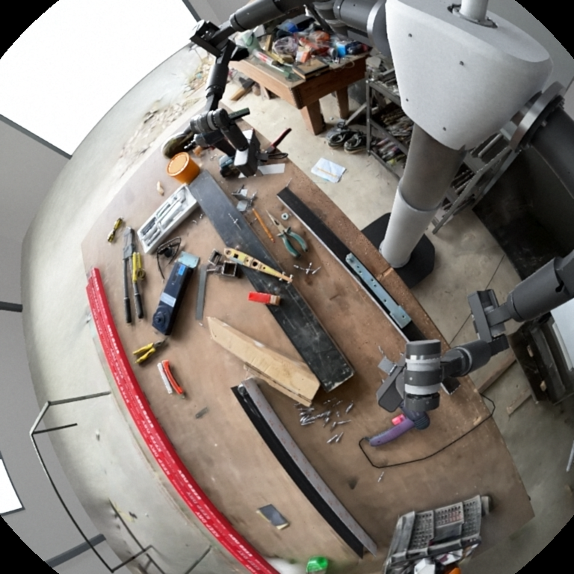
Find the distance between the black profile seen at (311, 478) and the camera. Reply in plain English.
From the viewpoint of this photo, the black profile seen at (311, 478) is 0.647 m away.

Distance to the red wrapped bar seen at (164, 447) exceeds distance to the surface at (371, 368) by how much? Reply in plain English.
The difference in camera distance, the red wrapped bar seen at (164, 447) minus the surface at (371, 368), is 0.111 m.

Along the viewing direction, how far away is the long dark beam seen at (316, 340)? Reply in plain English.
From the look of it, the long dark beam seen at (316, 340) is 0.726 m from the camera.

